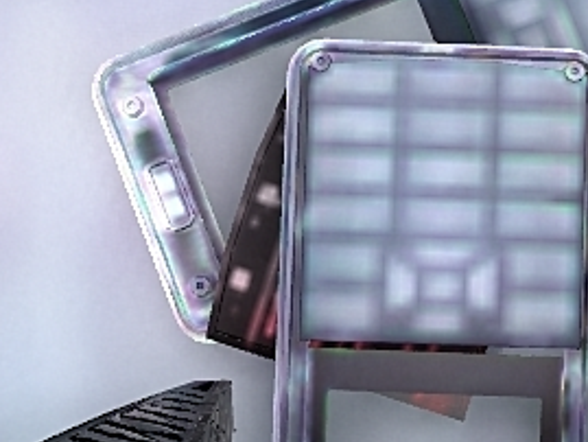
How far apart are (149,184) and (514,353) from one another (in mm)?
74

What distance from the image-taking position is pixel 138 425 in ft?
0.637

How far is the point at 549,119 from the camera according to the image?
245mm

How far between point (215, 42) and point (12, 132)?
42 mm

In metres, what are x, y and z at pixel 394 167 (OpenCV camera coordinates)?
(0.018, -0.010, 0.246)

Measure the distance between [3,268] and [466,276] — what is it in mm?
86

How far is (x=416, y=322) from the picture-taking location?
0.245 metres

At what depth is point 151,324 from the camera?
0.259 metres

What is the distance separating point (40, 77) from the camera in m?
0.266

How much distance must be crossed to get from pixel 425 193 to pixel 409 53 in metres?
0.025

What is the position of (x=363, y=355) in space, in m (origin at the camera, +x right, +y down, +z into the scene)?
(0.013, 0.024, 0.247)

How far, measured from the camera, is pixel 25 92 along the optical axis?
266 millimetres

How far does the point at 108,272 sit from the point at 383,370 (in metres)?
0.055

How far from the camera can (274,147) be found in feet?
0.820

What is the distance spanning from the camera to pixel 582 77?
0.245 m

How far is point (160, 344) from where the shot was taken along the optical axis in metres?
0.258

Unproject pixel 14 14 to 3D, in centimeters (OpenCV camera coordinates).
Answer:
(-5.3, -3.9, 26.8)
